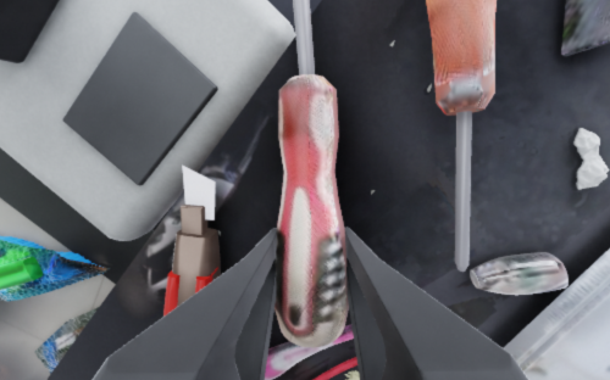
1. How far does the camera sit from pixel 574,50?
9.1 centimeters
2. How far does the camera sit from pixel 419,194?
12.6 centimeters
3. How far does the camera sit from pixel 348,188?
12.9 centimeters
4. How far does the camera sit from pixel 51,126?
35.6 centimeters
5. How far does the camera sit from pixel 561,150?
11.2 centimeters
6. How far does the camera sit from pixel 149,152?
34.3 centimeters
